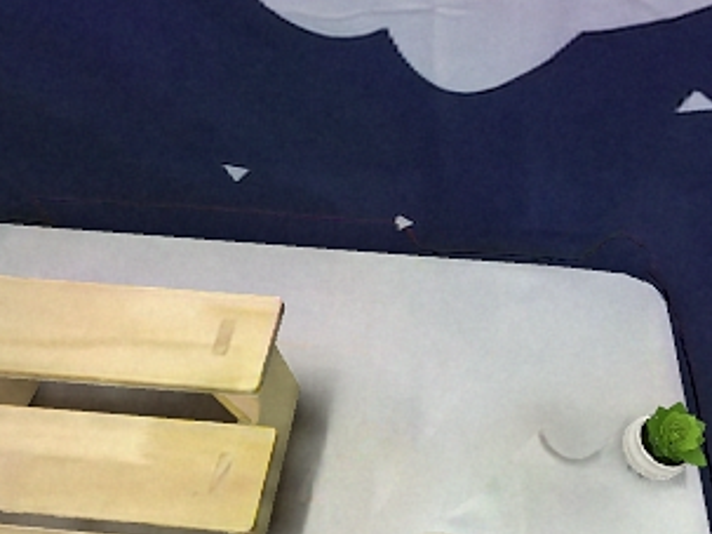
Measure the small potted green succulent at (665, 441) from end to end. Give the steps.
Real size ≈ 7.0 cm
Edge pixels: (625, 456), (704, 428)
Apparent size = √((704 - 625)² + (456 - 428)²) = 84 px
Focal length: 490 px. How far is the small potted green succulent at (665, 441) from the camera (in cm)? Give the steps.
Distance = focal length × real size / apparent size = 490 × 7.0 / 84 = 40.8 cm
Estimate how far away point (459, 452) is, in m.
0.441
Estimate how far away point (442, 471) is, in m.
0.433
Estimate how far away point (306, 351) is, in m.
0.491
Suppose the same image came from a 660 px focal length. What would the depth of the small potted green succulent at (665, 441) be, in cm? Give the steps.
Distance = focal length × real size / apparent size = 660 × 7.0 / 84 = 55.0 cm
